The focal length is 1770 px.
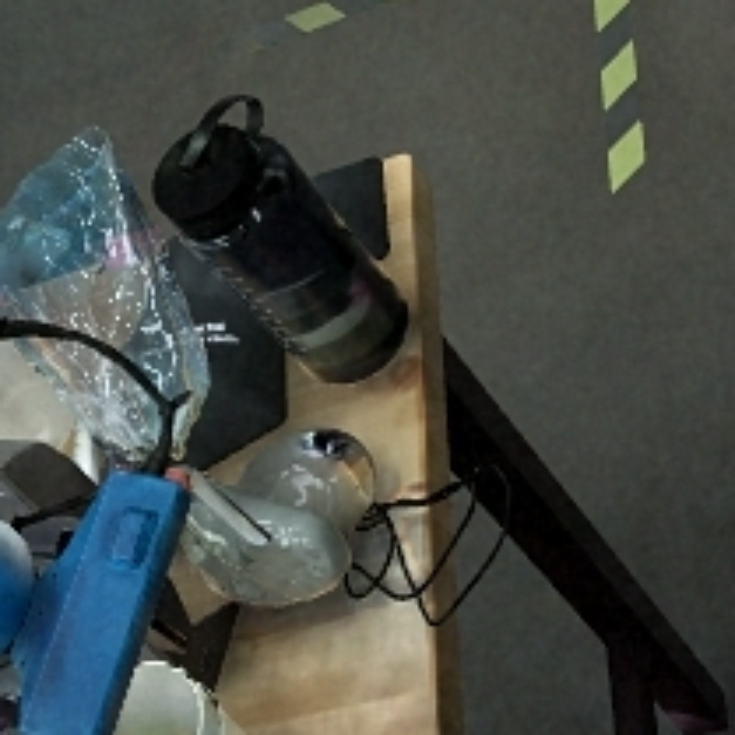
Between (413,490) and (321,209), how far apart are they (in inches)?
7.09

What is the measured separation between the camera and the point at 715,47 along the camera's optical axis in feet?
8.297

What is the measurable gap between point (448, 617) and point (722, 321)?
4.336ft

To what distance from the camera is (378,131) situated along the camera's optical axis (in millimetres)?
2742

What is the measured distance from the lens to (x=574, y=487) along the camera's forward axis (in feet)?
7.356

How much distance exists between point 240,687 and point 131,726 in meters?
0.097

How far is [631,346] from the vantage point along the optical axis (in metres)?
2.320

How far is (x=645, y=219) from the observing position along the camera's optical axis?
242.2 cm

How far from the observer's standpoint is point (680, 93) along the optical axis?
251.3 centimetres

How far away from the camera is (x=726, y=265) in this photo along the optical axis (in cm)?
232.3

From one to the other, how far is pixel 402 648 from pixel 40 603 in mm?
290

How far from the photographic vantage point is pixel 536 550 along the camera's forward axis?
1.597 m

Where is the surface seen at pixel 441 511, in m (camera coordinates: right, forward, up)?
(0.046, 1.101, -0.090)

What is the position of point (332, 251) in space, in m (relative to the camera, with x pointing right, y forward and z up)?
(-0.021, 1.072, 0.068)

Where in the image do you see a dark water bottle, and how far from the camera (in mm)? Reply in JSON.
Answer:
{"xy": [297, 290], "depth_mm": 1068}
